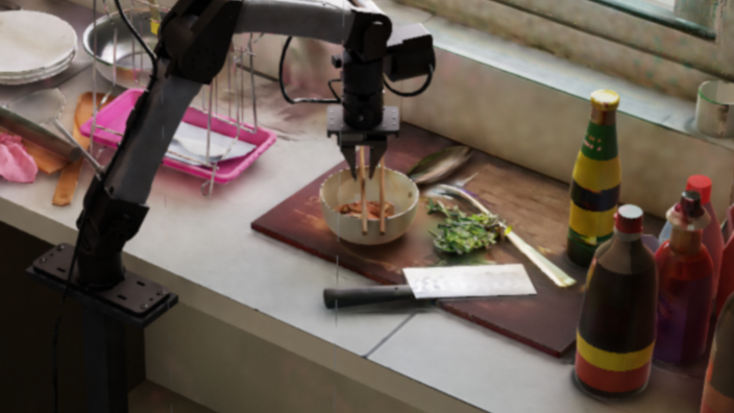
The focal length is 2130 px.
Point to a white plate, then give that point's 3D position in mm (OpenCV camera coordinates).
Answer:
[2,37], at (-600, -279, 3510)

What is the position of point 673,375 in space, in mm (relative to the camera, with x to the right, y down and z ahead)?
(408, 226, 2843)

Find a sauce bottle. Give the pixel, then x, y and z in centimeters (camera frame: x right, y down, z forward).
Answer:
[600,365], at (30.2, 20.6, 276.5)

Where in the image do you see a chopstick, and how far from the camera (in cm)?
(362,190), 304.6 cm

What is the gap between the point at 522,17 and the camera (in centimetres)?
322.9

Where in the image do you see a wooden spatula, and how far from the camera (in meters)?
[58,200], 3.142 meters

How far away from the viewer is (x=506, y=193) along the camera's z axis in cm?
318.0

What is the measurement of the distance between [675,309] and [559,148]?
0.458 metres

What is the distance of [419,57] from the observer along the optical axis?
297.1 centimetres

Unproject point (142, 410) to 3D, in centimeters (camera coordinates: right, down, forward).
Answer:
(-41.6, 37.8, 394.7)

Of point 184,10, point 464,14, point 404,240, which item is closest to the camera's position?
point 184,10

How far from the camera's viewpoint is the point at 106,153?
10.709 feet

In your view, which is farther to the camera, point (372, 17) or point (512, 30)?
point (512, 30)

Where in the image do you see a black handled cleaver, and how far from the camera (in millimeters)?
(446, 285), 2975 millimeters

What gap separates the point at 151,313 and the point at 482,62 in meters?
0.660

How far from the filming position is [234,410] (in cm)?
391.7

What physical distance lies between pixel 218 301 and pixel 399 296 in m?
0.255

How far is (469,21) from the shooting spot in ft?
10.802

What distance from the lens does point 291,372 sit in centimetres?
377.7

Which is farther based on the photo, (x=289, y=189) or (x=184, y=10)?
(x=289, y=189)

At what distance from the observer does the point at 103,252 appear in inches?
113.95

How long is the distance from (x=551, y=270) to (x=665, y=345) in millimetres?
235
